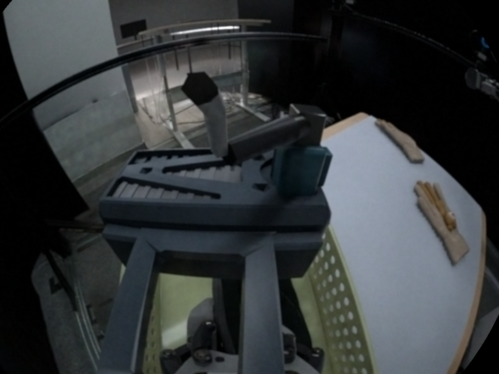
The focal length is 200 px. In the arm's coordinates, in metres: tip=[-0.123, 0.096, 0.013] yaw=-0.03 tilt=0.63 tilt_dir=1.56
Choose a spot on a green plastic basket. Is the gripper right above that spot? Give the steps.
Green plastic basket: at (322, 332)
Where the gripper would land: (239, 319)
Error right in the picture ≈ 0.096 m
Error up in the picture ≈ -0.025 m
Picture right, in the arm's axes = (cos(yaw), sin(yaw)) = (cos(-0.03), sin(-0.03)) = (1.000, -0.030)
Picture up, in the arm's axes = (-sin(yaw), cos(yaw)) = (0.030, 1.000)
Move = error right × picture right + error up × picture up = 0.096 × (1.000, -0.030) + (-0.025) × (0.030, 1.000) = (0.095, -0.028) m
Goal = tip + move = (-0.123, 0.096) + (0.095, -0.028) = (-0.028, 0.068) m
Length of the move = √(0.095² + (-0.028)²) = 0.099 m
Lined up (within 0.02 m)? 0.099 ≥ 0.02, so no
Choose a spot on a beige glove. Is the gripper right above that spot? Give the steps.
Beige glove: at (429, 199)
Where the gripper would land: (239, 319)
Error right in the picture ≈ 0.409 m
Error up in the picture ≈ 0.155 m
Picture right, in the arm's axes = (cos(yaw), sin(yaw)) = (cos(-0.03), sin(-0.03)) = (1.000, -0.030)
Picture up, in the arm's axes = (-sin(yaw), cos(yaw)) = (0.030, 1.000)
Move = error right × picture right + error up × picture up = 0.409 × (1.000, -0.030) + 0.155 × (0.030, 1.000) = (0.414, 0.143) m
Goal = tip + move = (-0.123, 0.096) + (0.414, 0.143) = (0.291, 0.239) m
Length of the move = √(0.414² + 0.143²) = 0.438 m
Lined up (within 0.02 m)? 0.438 ≥ 0.02, so no
